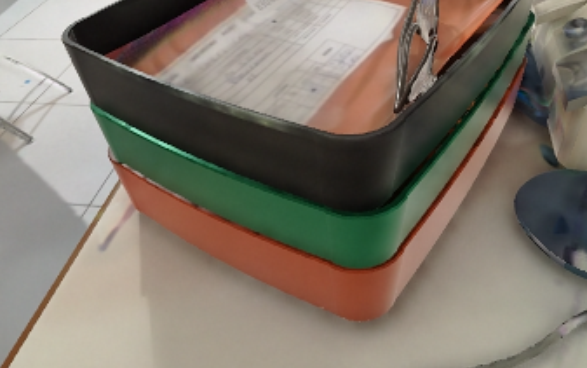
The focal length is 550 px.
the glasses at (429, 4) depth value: 29cm
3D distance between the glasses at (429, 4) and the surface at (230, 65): 12cm
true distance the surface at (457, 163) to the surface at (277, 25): 14cm
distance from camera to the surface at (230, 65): 30cm
